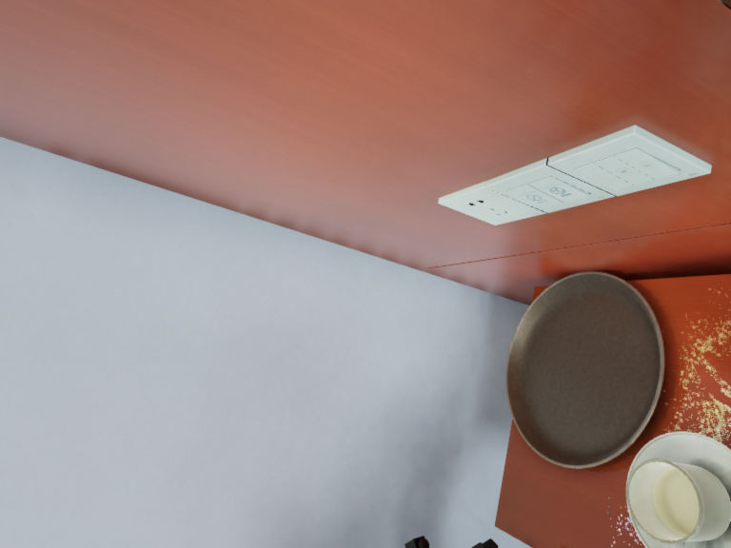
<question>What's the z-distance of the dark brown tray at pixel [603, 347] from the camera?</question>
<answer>Around 0.733 m</answer>
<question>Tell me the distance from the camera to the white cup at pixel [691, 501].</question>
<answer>Around 0.504 m</answer>
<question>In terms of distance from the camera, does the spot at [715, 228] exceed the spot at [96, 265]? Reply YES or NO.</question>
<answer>NO</answer>
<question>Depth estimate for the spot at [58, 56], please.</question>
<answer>Around 0.475 m</answer>
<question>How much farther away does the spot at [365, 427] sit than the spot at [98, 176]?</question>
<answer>Around 0.154 m</answer>
